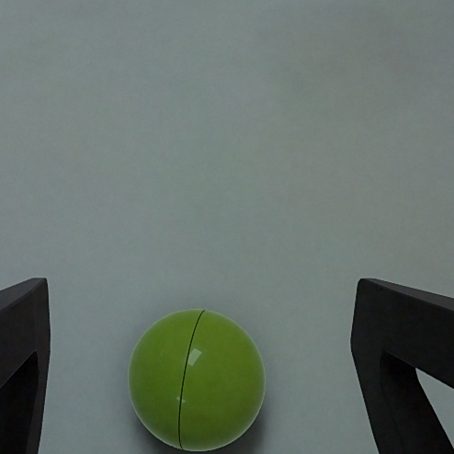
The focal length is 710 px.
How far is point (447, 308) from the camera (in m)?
0.09
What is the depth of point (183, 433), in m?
0.17
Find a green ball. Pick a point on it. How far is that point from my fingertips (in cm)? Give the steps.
Where the fingertips would meet: at (201, 311), depth ~ 12.5 cm
Green ball: at (198, 399), depth ~ 16.2 cm
Forward = object depth - fingertip depth = 16.2 - 12.5 = 3.7 cm
Right of the fingertips ~ 0.2 cm
Down from the fingertips ~ 2.7 cm
Straight-line distance = sqrt(forward**2 + right**2 + down**2) = sqrt(3.7**2 + 0.2**2 + 2.7**2) = 4.6 cm
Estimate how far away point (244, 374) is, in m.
0.17
